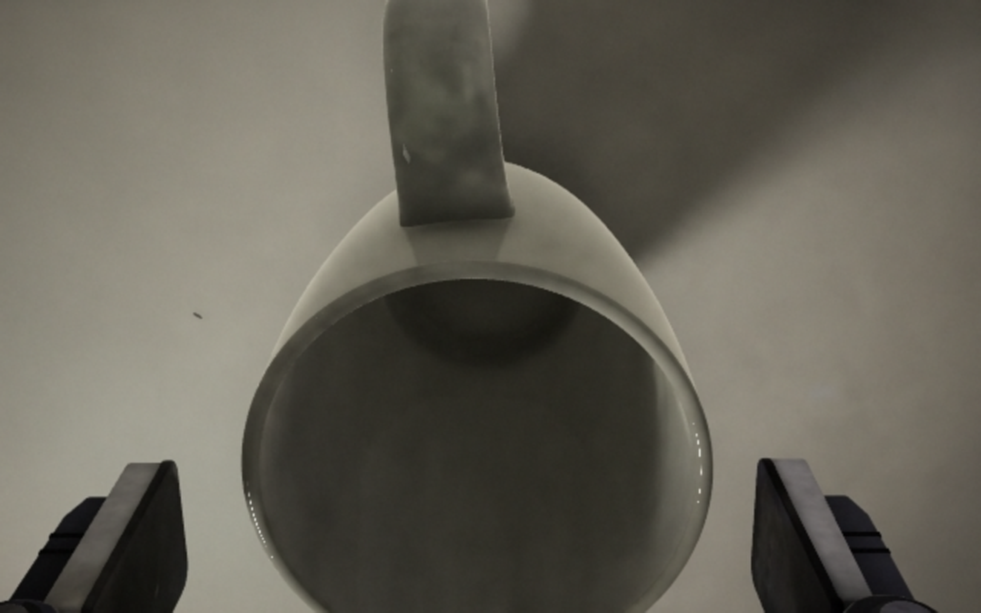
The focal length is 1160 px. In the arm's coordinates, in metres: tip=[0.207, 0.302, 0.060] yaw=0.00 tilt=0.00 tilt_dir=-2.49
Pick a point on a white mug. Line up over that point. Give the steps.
White mug: pixel (526, 331)
Spot straight below the gripper: (475, 284)
Gap right in the picture ≈ 0.012 m
Gap up in the picture ≈ -0.012 m
Picture right, in the arm's axes = (cos(yaw), sin(yaw)) = (cos(0.00), sin(0.00)) = (1.000, 0.000)
Picture up, in the arm's axes = (-sin(yaw), cos(yaw)) = (0.000, 1.000)
Move = gap right × picture right + gap up × picture up = 0.012 × (1.000, 0.000) + (-0.012) × (0.000, 1.000) = (0.012, -0.012) m
New position = tip + move = (0.207, 0.302) + (0.012, -0.012) = (0.219, 0.290) m
Distance to move = √(0.012² + (-0.012)²) = 0.017 m
Lined up to begin with (within 0.02 m)? 0.017 < 0.02, so yes
